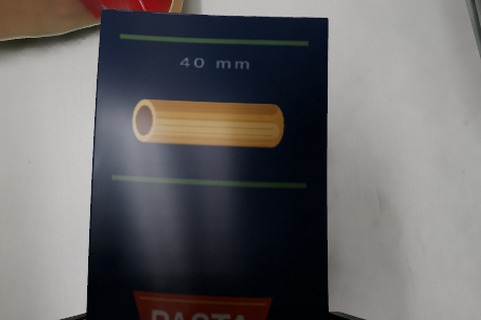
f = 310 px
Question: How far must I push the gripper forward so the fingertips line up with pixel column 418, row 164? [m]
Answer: 0.128 meters.

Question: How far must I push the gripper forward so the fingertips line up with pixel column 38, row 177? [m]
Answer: 0.116 meters.

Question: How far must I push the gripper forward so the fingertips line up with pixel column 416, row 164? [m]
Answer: 0.128 meters.

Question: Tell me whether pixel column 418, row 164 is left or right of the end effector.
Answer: Right.

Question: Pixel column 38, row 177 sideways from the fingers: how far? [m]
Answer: 0.136 meters to the left.

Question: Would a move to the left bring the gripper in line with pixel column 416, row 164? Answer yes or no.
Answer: No.

